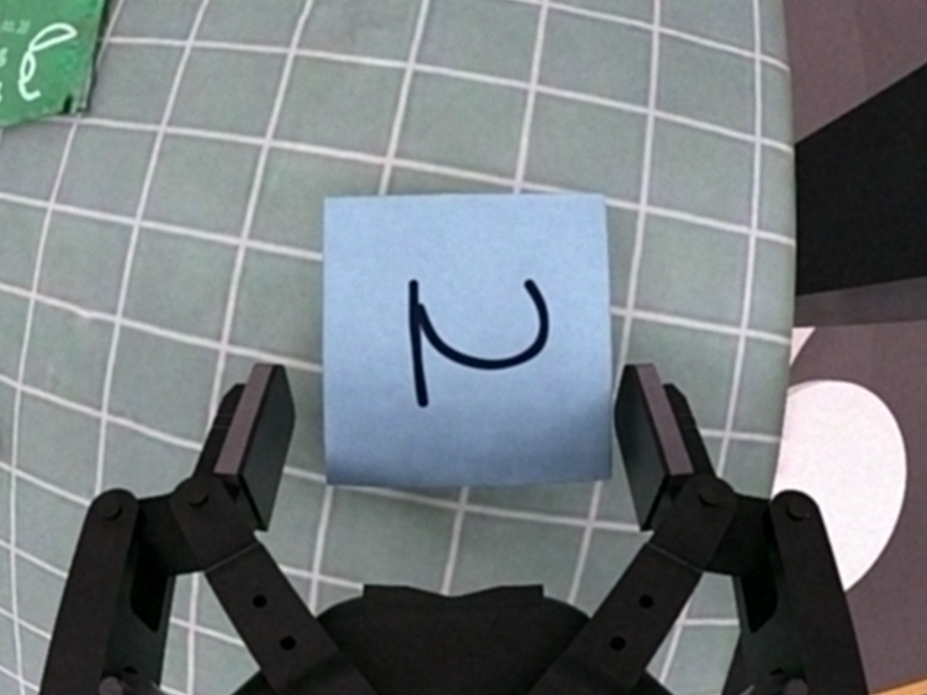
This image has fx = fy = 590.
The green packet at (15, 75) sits 21 centimeters from the camera.
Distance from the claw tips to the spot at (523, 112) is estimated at 11 centimeters.
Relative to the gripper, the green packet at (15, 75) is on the left.
